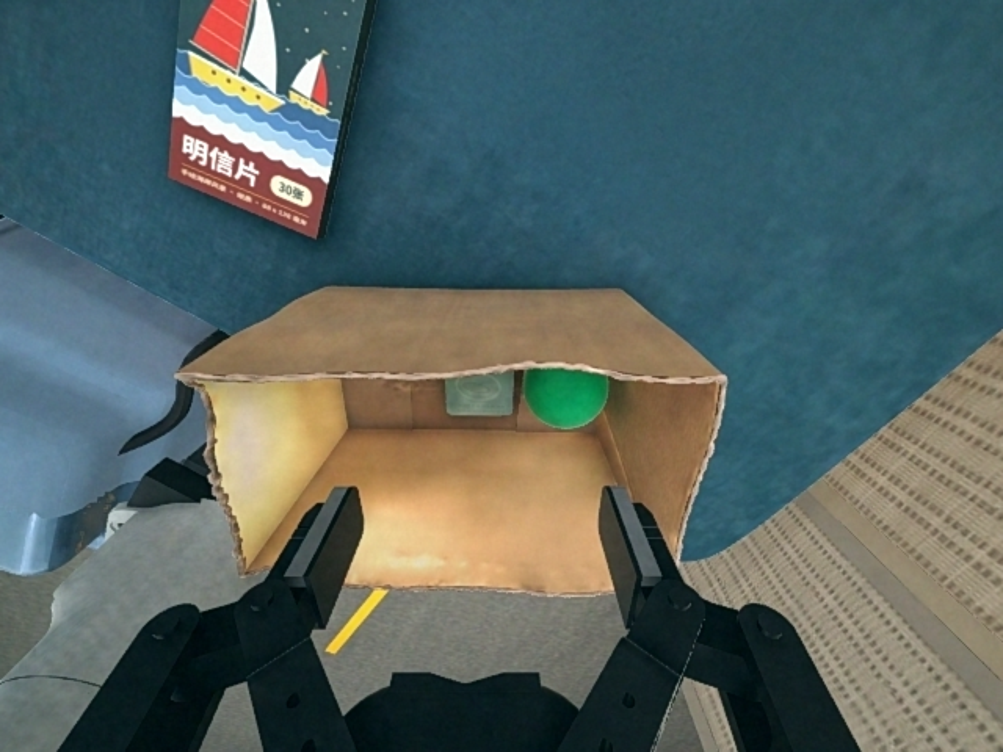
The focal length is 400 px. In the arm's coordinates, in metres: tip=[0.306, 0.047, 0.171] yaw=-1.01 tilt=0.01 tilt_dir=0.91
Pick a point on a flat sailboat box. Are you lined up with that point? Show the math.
Flat sailboat box: at (237, 127)
Going straight down, the gripper lands at: (492, 337)
Gap right in the picture ≈ -0.154 m
Gap up in the picture ≈ 0.136 m
Picture right, in the arm's axes = (cos(yaw), sin(yaw)) = (cos(-1.01), sin(-1.01)) = (0.532, -0.847)
Picture up, in the arm's axes = (-sin(yaw), cos(yaw)) = (0.847, 0.532)
Move = gap right × picture right + gap up × picture up = -0.154 × (0.532, -0.847) + 0.136 × (0.847, 0.532) = (0.033, 0.203) m
New position = tip + move = (0.306, 0.047) + (0.033, 0.203) = (0.339, 0.250) m
Length of the move = √(0.033² + 0.203²) = 0.206 m
Lined up (within 0.02 m)? 0.206 ≥ 0.02, so no
